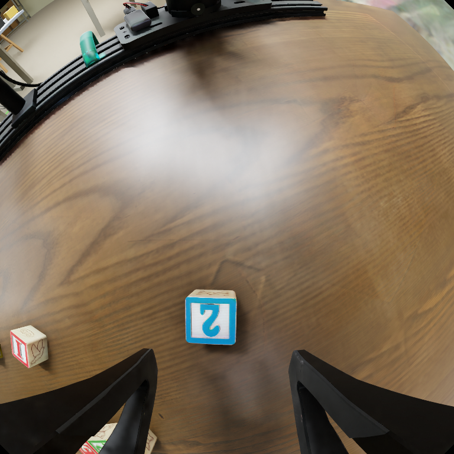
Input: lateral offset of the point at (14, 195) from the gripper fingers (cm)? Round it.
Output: 25 cm to the left, approximately.
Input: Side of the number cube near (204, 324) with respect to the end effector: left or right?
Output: For the number cube near (204, 324), it's left.
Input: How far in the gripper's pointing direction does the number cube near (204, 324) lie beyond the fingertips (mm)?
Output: Close to 39 mm.
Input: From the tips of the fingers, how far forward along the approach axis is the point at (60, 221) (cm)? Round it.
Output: About 9 cm.
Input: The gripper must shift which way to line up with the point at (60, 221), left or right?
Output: Pretty sure it's left.
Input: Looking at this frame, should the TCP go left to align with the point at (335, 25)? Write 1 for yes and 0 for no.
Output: 0
